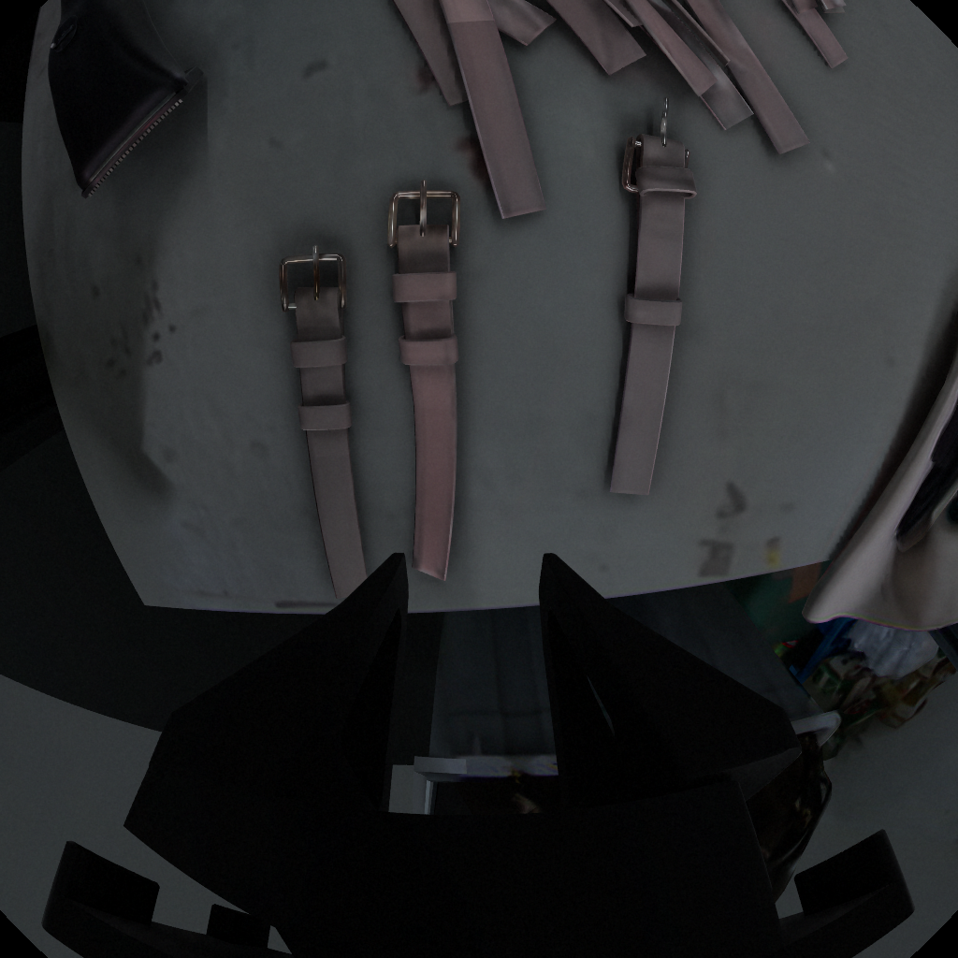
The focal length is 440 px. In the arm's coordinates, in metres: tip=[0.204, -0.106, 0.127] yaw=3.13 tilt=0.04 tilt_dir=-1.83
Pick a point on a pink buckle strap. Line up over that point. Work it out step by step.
Pink buckle strap: at (658, 176)
Spot straight below the gripper: (470, 441)
Gap right in the image ≈ 0.068 m
Gap up in the image ≈ 0.115 m
Image right, in the arm's axes = (cos(yaw), sin(yaw)) = (cos(3.13), sin(3.13)) = (-1.000, 0.012)
Image up, in the arm's axes = (-sin(yaw), cos(yaw)) = (-0.012, -1.000)
Move = gap right × image right + gap up × image up = 0.068 × (-1.000, 0.012) + 0.115 × (-0.012, -1.000) = (-0.069, -0.114) m
Goal = tip + move = (0.204, -0.106) + (-0.069, -0.114) = (0.135, -0.220) m
Distance to move = √((-0.069)² + (-0.114)²) = 0.133 m
Already lined up (within 0.02 m)? 0.133 ≥ 0.02, so no
